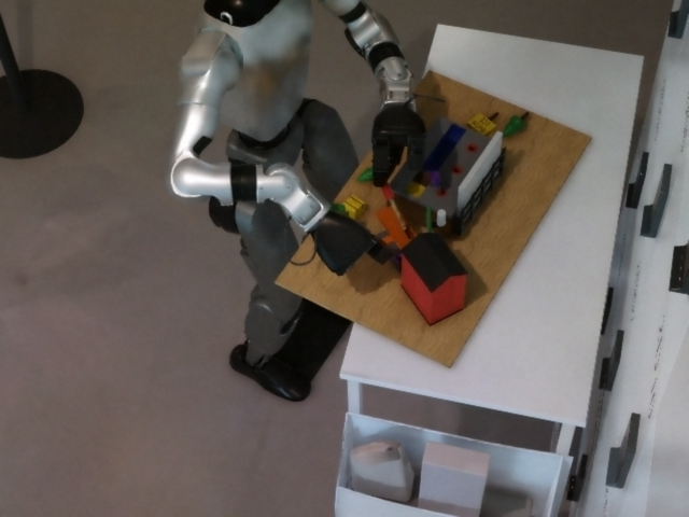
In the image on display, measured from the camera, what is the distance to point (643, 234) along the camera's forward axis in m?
1.827

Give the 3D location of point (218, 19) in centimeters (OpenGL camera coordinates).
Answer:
(-20.2, 38.0, -212.4)

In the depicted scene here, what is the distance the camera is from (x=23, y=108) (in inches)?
135.54

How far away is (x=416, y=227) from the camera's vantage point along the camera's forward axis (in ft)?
7.586

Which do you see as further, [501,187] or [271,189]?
[501,187]

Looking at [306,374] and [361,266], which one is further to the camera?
[306,374]

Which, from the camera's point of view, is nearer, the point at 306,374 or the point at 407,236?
the point at 407,236

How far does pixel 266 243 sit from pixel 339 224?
0.404m

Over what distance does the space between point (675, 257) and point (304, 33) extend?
1.086 m

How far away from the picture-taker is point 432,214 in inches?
89.37

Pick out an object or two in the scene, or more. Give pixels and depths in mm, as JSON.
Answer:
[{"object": "light grey slab", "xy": [473, 184], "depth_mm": 2243}]

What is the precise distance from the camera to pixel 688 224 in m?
1.410

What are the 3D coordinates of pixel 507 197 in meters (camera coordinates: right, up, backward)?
(0.287, 0.107, -2.344)

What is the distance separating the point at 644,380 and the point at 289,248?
1.042 metres

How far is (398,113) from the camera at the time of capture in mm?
2171

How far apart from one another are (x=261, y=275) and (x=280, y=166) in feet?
1.706

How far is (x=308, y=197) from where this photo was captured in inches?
81.63

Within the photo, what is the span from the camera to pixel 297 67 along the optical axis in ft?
7.432
